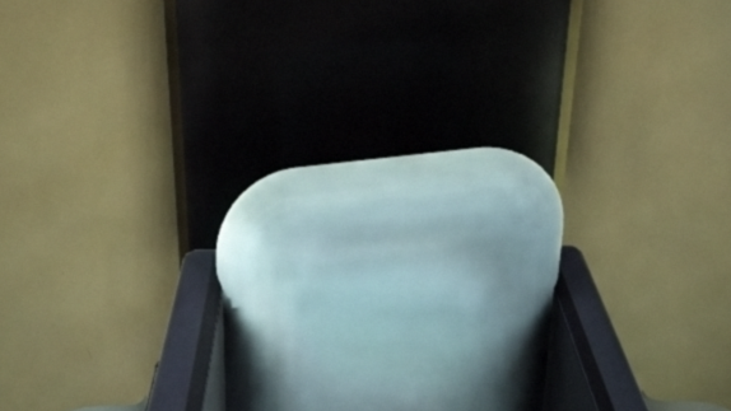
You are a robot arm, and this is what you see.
Please compute the straight-line distance between the surface at [620, 152] and the surface at [237, 150]. Measure in inches. Tell me briefly.
3.0 in or so.
Let me know the depth of the surface at [186, 234]. Measure in inches. Tell me briefly.
Roughly 6.5 in.
Depth reading at the surface at [228, 48] (inches)? Tell me briefly.
It's 6.0 in away.
The surface at [237, 150]: more than 4 in from the lens or not? (Y/N)
Y
What is the distance between the camera and the surface at [46, 164] (inches)? Tell me briefly.
Roughly 6.6 in from the viewpoint.
Does the surface at [134, 264] fall at a range of less than 4 in from the camera? (Y/N)
N
How much distance separates the camera from the surface at [497, 101] (inches)? Tell me briefly.
6.1 in, roughly.
The surface at [620, 152] — depth (inches)? Tell me briefly.
Its depth is about 6.7 in.
